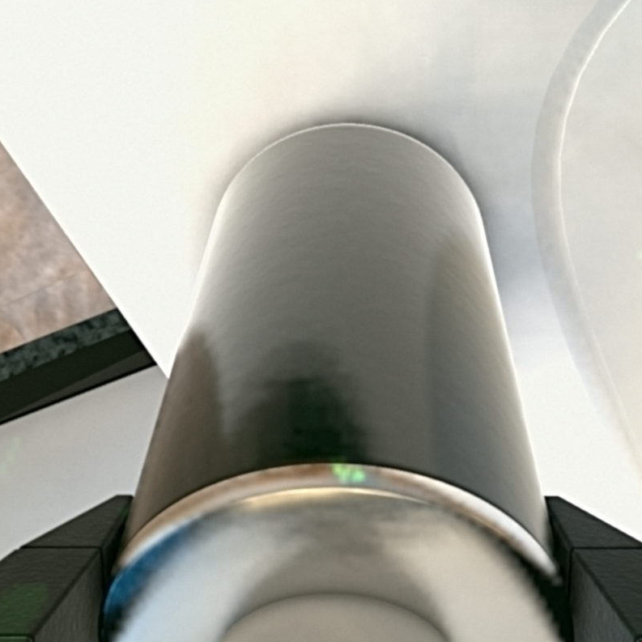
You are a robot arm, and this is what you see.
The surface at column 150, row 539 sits 0.120 m from the camera.
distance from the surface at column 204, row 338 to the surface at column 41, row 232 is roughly 1.072 m
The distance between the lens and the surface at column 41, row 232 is 1.173 m.
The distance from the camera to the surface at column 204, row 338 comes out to 0.156 m.
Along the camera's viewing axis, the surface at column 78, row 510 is 0.954 m out.
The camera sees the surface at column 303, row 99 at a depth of 0.213 m.
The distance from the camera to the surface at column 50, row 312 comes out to 1.233 m.
